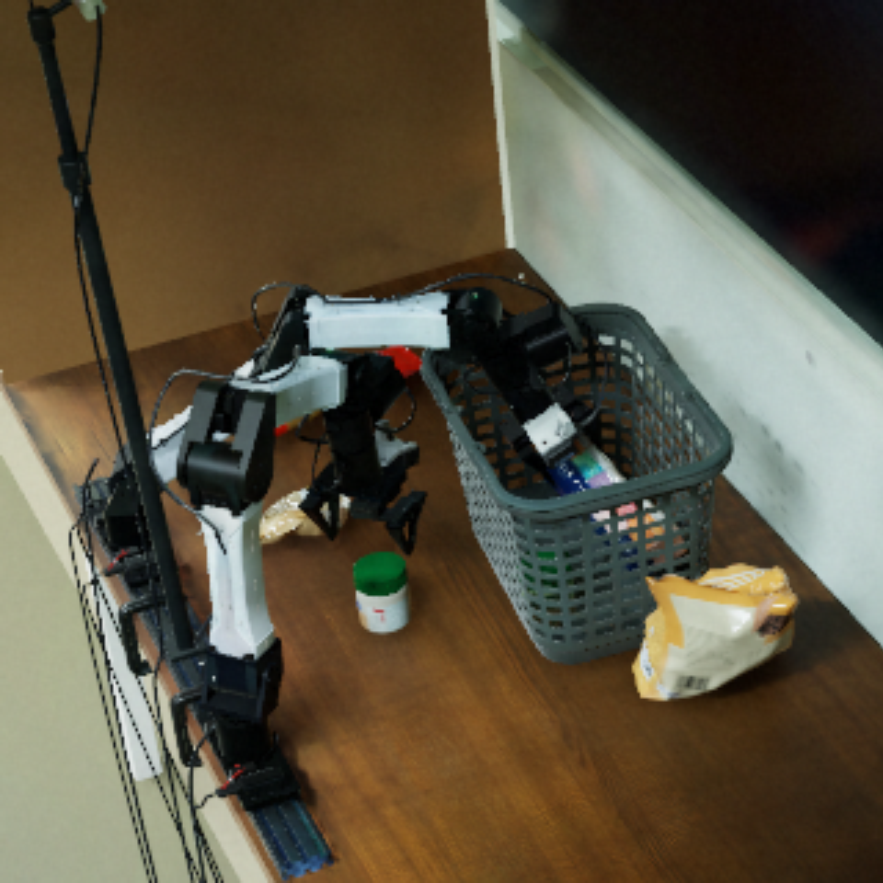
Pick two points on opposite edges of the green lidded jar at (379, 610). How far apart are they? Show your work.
Real span ≈ 6.6 cm
Edge pixels: (359, 614), (410, 606)
Span in the image = √((410 − 359)² + (614 − 606)²) = 52 px
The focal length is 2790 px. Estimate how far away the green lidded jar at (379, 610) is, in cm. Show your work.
Depth = focal length × real span / span in the image = 2790 × 6.6 / 52 = 354.1 cm
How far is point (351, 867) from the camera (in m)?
3.17
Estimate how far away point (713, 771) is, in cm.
328.1
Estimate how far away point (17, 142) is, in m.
3.92
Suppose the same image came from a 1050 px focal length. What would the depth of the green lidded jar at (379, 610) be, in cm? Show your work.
Depth = focal length × real span / span in the image = 1050 × 6.6 / 52 = 133.3 cm
